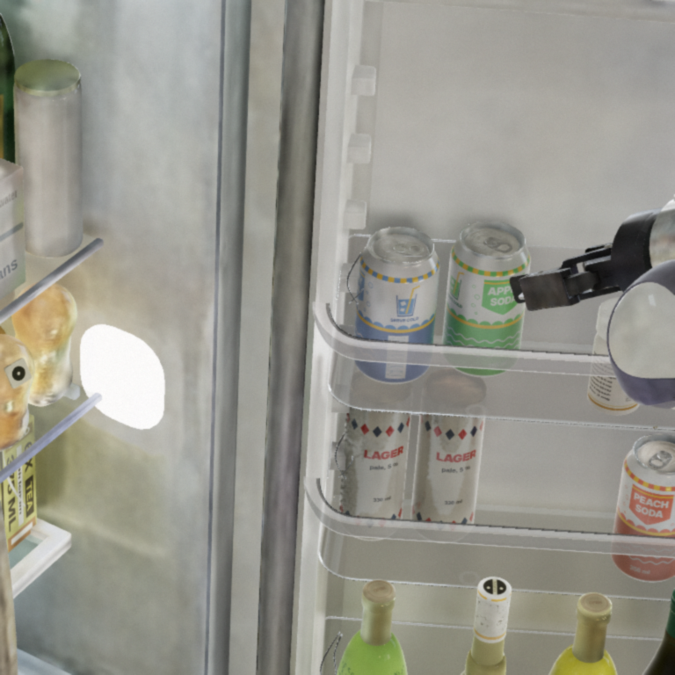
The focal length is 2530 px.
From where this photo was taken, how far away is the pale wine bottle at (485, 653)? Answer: 2.17 m.
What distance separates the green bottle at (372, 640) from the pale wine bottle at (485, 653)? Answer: 0.10 m.
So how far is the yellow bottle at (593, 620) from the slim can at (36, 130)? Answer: 0.62 m.
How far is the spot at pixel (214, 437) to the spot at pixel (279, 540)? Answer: 0.11 m.
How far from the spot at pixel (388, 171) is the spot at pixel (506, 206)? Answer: 0.10 m.
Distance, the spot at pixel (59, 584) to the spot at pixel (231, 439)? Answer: 0.29 m.
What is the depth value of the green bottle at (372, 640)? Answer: 2.17 m.
